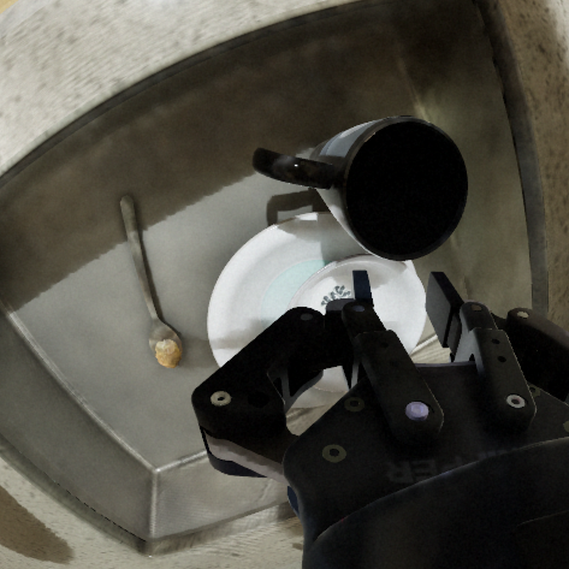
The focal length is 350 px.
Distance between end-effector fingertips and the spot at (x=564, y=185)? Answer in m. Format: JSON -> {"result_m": 0.202}
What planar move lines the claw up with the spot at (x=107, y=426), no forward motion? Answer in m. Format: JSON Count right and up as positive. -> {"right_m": -0.326, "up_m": -0.261}
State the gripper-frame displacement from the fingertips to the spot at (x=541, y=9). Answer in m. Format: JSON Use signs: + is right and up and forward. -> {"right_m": 0.132, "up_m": 0.192, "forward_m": 0.091}
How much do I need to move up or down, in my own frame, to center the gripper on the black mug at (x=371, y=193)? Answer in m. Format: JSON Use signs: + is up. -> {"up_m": 0.020}
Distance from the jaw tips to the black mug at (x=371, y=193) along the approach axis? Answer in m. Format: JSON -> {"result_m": 0.159}
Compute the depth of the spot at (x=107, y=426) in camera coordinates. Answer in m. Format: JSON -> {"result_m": 0.366}
